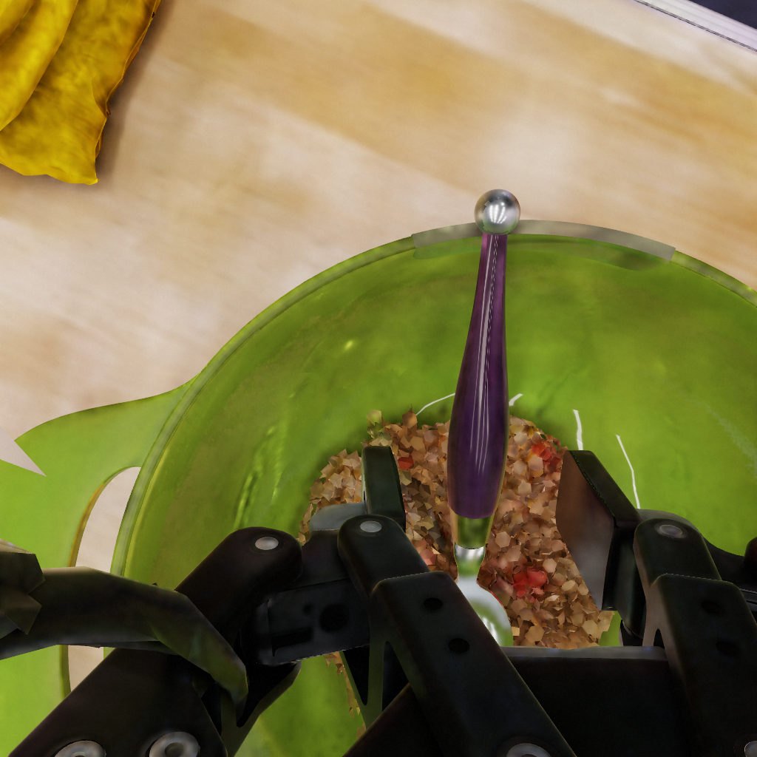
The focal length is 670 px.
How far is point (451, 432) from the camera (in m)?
0.17
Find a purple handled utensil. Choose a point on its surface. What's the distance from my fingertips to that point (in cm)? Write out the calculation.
Where the fingertips would meet: at (473, 481), depth ≈ 17.1 cm
Purple handled utensil: at (475, 418), depth ≈ 16.7 cm
Ahead = object depth - fingertip depth = 16.7 - 17.1 = -0.4 cm
Right of the fingertips ≈ 0.0 cm
Down from the fingertips ≈ -1.6 cm
Distance = √(ahead² + right² + down²) = √((-0.4)² + 0.0² + (-1.6)²) = 1.6 cm
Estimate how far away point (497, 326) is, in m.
0.16
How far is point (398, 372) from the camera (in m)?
0.22
